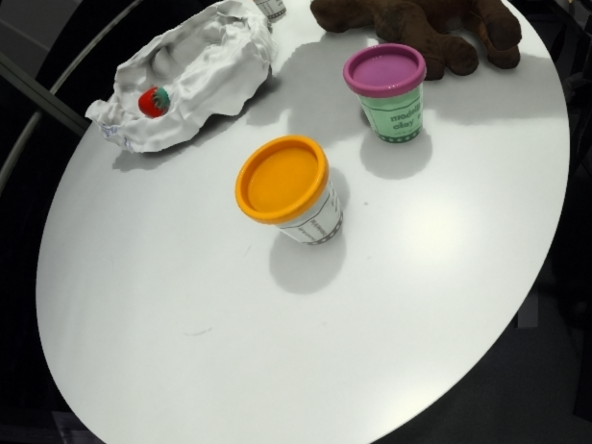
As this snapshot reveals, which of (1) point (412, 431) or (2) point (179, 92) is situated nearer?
(2) point (179, 92)

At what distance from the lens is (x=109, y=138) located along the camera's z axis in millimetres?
310

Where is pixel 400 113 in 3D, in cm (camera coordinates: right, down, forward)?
(6.3, -6.5, 15.3)

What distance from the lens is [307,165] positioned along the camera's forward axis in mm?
141

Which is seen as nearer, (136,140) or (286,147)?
(286,147)

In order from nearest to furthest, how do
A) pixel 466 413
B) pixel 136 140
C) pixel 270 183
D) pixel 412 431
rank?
pixel 270 183
pixel 136 140
pixel 466 413
pixel 412 431

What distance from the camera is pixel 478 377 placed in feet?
1.954

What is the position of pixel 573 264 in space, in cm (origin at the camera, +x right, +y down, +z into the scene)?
(87.5, 13.1, 56.8)

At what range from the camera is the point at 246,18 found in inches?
13.28

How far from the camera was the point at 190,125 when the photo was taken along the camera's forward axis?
0.893ft

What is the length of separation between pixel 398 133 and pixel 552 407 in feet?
3.070

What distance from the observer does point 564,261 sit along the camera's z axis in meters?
0.588

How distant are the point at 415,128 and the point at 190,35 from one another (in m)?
0.419

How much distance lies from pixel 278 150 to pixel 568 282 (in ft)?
3.181

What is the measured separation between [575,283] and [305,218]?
0.970 meters

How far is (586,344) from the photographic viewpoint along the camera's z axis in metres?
0.438

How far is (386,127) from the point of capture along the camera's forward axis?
16.8 centimetres
